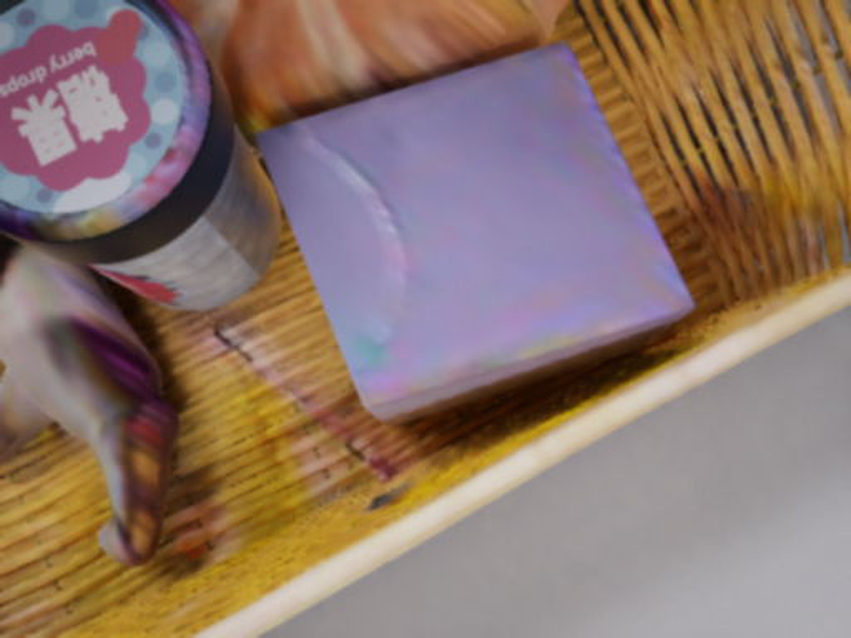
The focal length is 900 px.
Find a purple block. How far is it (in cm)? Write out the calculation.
Position in the image: (499, 161)
Opposite edges: (317, 293), (628, 167)
Size in the image = sqrt((628 - 317)**2 + (293 - 167)**2) = 336 px
Physical size ~ 6.4 cm
Depth = focal length * physical size / size in the image = 900 * 6.4 / 336 = 17.1 cm
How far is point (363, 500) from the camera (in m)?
0.205
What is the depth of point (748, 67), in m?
0.204
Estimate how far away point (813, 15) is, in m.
0.189
